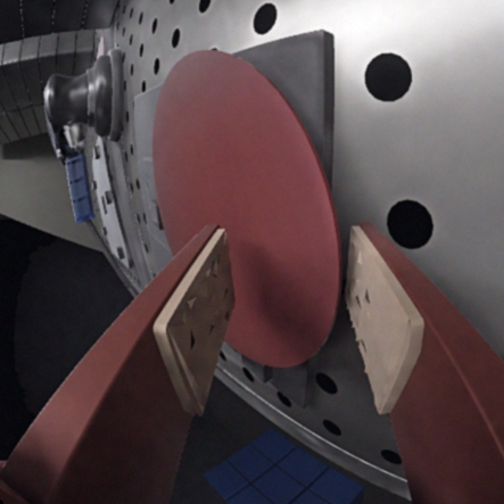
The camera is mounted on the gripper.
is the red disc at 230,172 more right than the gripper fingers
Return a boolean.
false
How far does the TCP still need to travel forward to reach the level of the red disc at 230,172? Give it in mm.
14 millimetres or so.
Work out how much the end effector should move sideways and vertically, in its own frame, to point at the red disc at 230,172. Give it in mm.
It's 17 millimetres to the left and 23 millimetres up.
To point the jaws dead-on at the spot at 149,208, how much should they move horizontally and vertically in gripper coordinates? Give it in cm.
Aligning the claw with the spot at 149,208 in the gripper's frame takes 10.9 centimetres to the left and 1.7 centimetres down.
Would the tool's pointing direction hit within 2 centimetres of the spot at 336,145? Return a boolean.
false
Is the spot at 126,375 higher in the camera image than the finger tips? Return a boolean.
False.
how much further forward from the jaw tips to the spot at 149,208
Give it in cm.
Approx. 12.2 centimetres.
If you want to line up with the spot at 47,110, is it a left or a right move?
I'd say left.
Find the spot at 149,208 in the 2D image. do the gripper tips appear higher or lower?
The gripper tips are lower in the 2D image.
